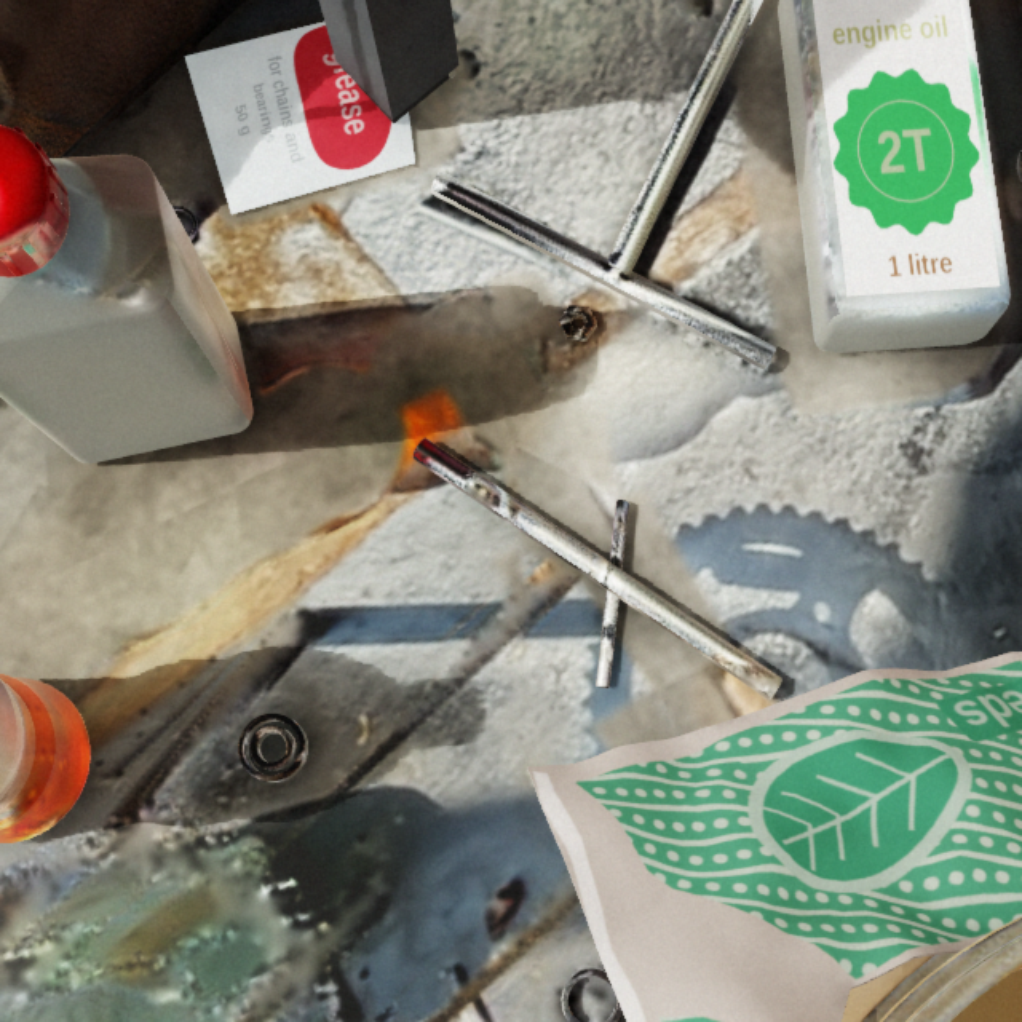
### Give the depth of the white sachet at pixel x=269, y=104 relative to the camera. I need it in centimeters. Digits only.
70.8

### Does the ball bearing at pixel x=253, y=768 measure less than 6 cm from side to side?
Yes.

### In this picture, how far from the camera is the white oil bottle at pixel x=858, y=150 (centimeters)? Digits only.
64.2

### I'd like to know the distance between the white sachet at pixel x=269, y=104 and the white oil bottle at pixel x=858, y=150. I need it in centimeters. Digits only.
27.8

